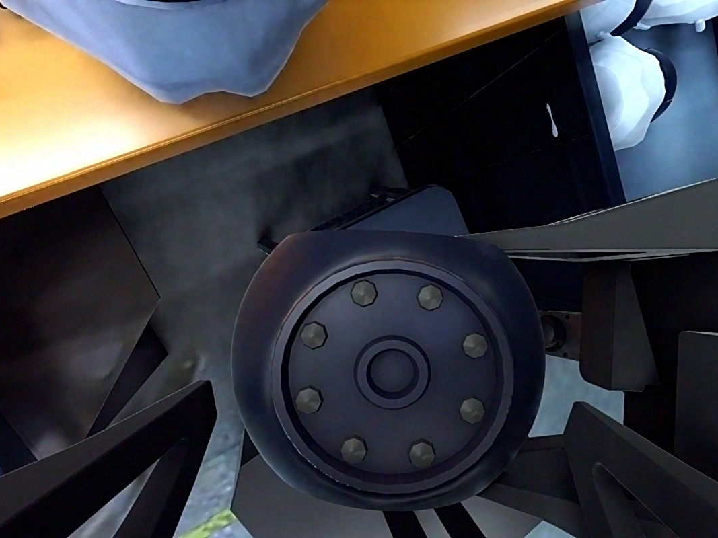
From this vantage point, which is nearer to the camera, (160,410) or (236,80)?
(160,410)

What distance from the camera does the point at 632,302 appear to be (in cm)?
14.2

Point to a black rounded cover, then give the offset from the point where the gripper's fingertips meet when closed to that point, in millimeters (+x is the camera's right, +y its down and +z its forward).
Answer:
(332, 405), offset (-15, -6, -13)

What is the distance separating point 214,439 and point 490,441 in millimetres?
1040

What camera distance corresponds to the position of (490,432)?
0.086m

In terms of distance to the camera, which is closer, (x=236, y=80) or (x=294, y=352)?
(x=294, y=352)

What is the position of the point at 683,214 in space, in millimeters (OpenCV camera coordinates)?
(89, -15, 98)

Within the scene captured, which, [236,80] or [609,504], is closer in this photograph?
[609,504]

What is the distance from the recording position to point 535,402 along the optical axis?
0.100 metres

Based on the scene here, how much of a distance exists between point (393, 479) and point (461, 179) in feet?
2.251

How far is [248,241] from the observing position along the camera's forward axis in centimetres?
94.9

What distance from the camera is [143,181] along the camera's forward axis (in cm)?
88.8

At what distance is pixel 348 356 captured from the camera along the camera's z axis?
0.302 feet

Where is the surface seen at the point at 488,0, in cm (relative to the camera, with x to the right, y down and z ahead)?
(8.8, -18.1, 24.9)

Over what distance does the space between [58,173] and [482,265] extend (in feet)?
0.721

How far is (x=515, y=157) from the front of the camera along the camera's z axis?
55.3 centimetres

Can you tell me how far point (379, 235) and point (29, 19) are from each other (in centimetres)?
16.4

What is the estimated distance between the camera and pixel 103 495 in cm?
6.9
